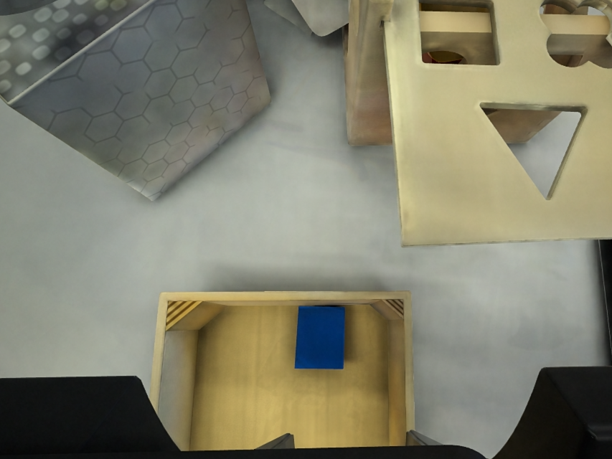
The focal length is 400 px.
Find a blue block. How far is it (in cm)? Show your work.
Pixel: (325, 322)
Opposite edges: (319, 368), (320, 307)
Size in pixels = √((320 - 319)² + (368 - 307)²) = 61 px
Actual size ≈ 3.7 cm
Depth = focal length · actual size / size in pixels = 400 · 3.7 / 61 = 24.3 cm
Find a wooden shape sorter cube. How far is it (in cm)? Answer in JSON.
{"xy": [445, 134], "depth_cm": 16.7}
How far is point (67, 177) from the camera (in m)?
0.28
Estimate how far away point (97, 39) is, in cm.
16.0
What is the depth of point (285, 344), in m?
0.26
